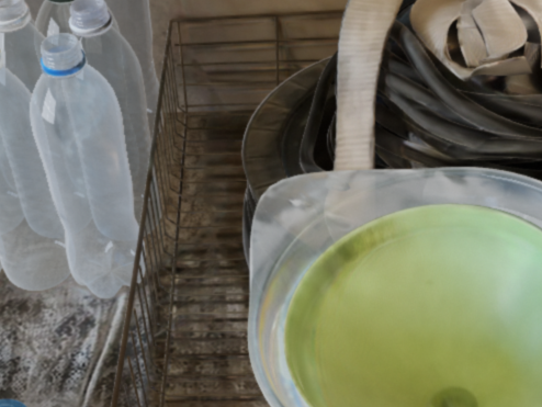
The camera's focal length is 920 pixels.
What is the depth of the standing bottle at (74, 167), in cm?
64.6
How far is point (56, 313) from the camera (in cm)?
74.2
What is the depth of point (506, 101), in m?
0.575
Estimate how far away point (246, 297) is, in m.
0.738
